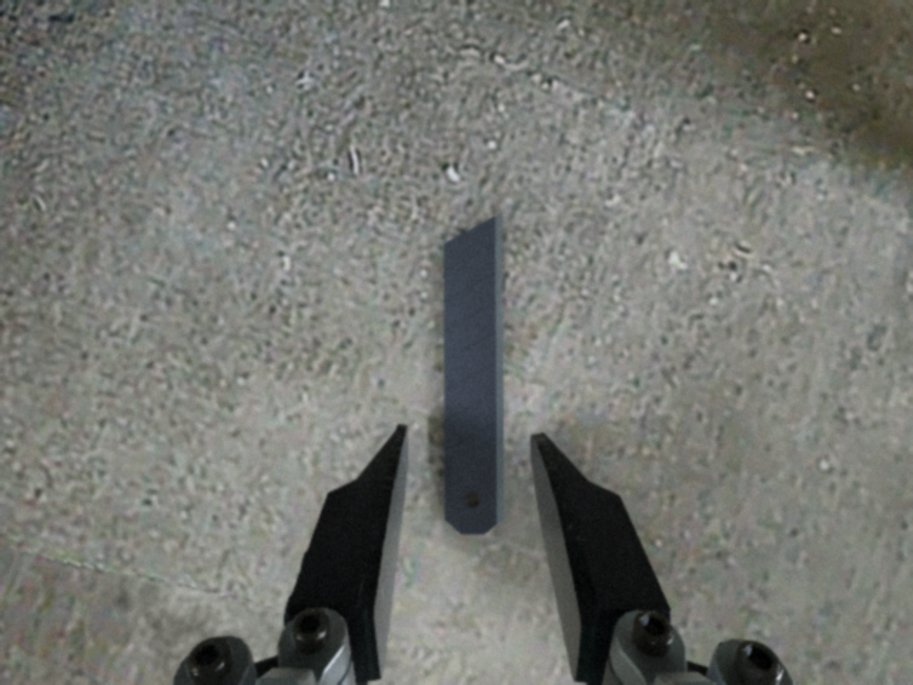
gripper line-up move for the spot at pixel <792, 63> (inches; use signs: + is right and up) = 4.0, 3.9
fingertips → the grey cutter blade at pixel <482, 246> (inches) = 2.3
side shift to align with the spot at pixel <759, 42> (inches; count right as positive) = 3.6
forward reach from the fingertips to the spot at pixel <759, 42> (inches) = 2.5
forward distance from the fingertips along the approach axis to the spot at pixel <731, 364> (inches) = 0.8
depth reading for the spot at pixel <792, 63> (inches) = 6.0
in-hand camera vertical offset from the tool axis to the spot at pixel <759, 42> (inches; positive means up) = 4.1
